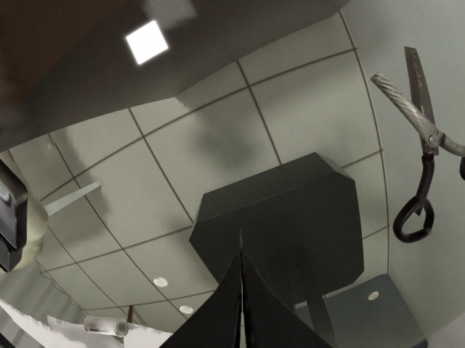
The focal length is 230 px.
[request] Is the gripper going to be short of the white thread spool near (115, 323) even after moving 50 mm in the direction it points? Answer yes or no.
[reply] no
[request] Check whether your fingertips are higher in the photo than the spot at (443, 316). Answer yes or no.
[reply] Yes.
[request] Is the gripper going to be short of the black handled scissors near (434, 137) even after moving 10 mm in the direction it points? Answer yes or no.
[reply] yes
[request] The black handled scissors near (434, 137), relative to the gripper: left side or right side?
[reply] Right.
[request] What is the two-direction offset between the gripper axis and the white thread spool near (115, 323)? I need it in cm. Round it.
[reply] Move the gripper 12 cm to the left and 12 cm down.
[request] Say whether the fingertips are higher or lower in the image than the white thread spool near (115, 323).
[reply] In the image, the fingertips appear higher than the white thread spool near (115, 323).
